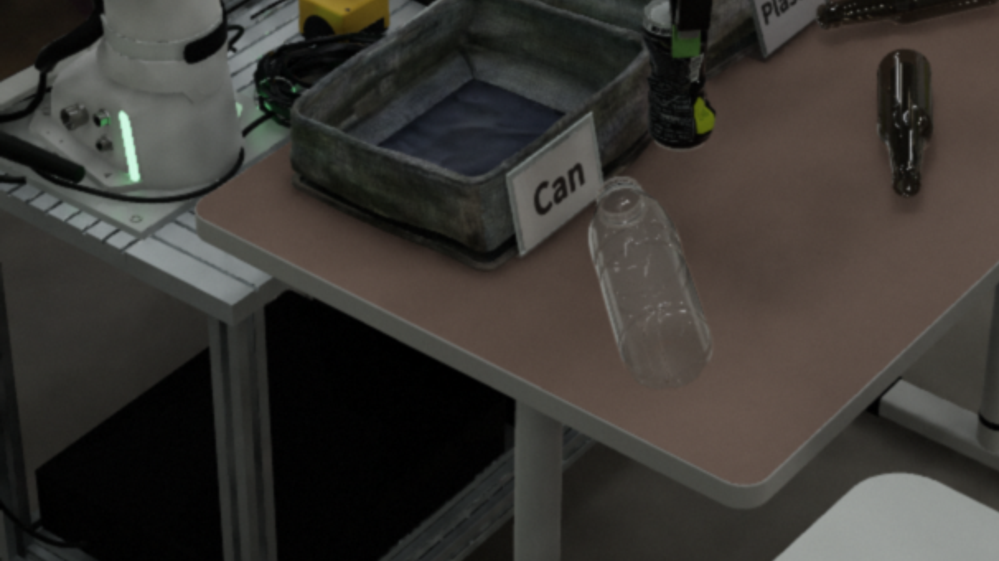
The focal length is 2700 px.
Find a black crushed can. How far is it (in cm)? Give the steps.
Position in the image: (683, 124)
Edges: (649, 74), (705, 70)
Apparent span = √((705 - 649)² + (74 - 70)²) = 56 px
True span ≈ 4.9 cm
Depth = focal length × true span / apparent span = 2700 × 4.9 / 56 = 236.3 cm
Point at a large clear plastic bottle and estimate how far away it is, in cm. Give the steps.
Position in the image: (620, 220)
Edges: (603, 297), (688, 268)
Apparent span = √((688 - 603)² + (297 - 268)²) = 90 px
True span ≈ 7.4 cm
Depth = focal length × true span / apparent span = 2700 × 7.4 / 90 = 222.0 cm
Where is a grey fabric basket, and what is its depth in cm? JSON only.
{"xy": [406, 99], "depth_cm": 252.1}
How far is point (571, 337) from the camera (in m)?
2.251
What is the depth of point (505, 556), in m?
3.278
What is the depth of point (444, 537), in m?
3.130
